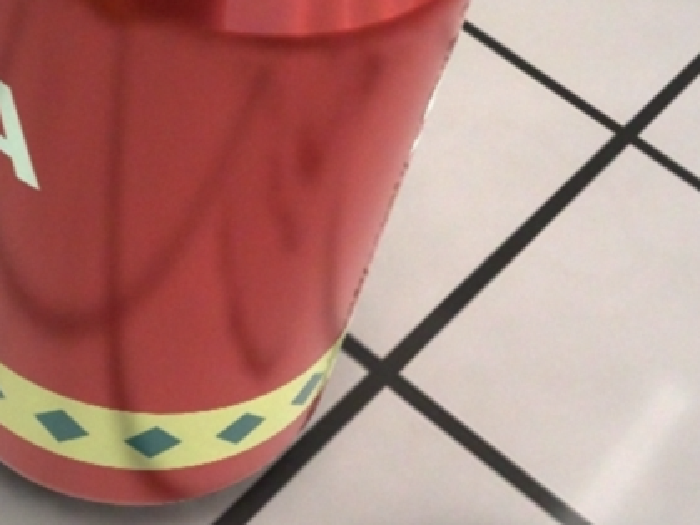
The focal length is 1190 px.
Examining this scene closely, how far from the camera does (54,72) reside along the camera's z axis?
12.2 centimetres

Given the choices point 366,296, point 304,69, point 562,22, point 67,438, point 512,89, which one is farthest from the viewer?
point 562,22

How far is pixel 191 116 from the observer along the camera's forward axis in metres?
0.122

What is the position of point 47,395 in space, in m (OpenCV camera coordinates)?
(-0.041, 0.018, 0.163)

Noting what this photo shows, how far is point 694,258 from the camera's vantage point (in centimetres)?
25.9

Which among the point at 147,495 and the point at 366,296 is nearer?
the point at 147,495

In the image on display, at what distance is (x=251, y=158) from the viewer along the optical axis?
128 millimetres

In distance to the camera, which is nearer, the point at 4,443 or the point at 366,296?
the point at 4,443

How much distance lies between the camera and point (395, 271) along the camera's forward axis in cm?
23.7

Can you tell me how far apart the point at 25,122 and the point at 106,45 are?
0.057ft

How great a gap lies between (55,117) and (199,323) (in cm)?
3.5

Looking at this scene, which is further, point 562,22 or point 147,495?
point 562,22

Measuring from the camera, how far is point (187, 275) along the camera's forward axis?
14.2 centimetres

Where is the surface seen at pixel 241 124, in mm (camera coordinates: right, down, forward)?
(-11, -14, 124)

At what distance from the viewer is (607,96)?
29.0 centimetres

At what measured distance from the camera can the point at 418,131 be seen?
149 mm

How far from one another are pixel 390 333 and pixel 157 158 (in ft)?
0.348

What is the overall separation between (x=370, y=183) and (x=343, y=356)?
8.1 cm

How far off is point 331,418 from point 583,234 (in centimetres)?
7.8

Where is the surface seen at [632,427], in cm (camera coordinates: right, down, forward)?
(5.4, 3.1, 22.5)

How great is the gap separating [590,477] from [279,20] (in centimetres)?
12.9

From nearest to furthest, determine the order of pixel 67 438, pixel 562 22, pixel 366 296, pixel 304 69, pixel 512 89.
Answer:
pixel 304 69
pixel 67 438
pixel 366 296
pixel 512 89
pixel 562 22

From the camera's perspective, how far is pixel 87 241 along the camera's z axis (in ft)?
0.454
